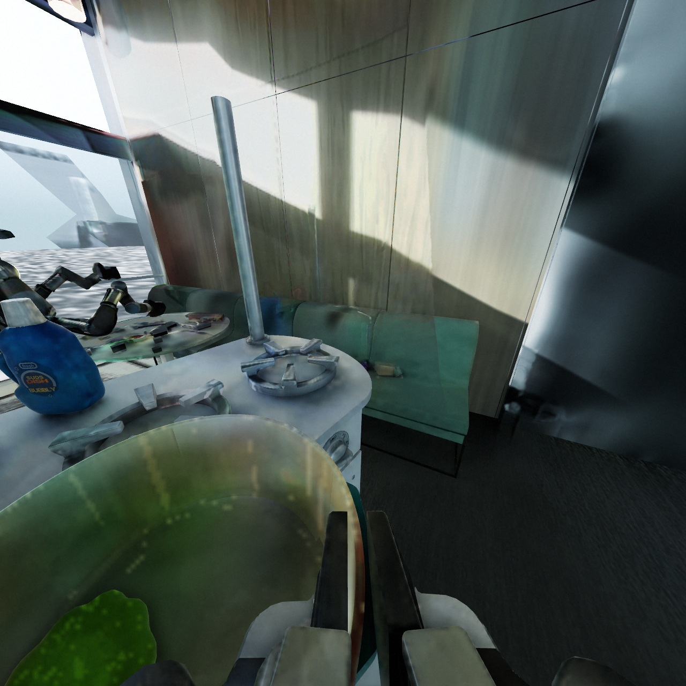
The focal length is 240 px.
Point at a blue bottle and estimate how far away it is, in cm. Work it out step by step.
Pixel: (52, 362)
Edges: (24, 326), (74, 412)
Size in the image = sqrt((74 - 24)^2 + (412 - 326)^2) = 99 px
Real size ≈ 10.0 cm
Distance = focal length * real size / size in the image = 240 * 10.0 / 99 = 24.2 cm
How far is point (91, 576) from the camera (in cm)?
10.5
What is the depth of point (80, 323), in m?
1.14
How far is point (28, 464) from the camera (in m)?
0.21
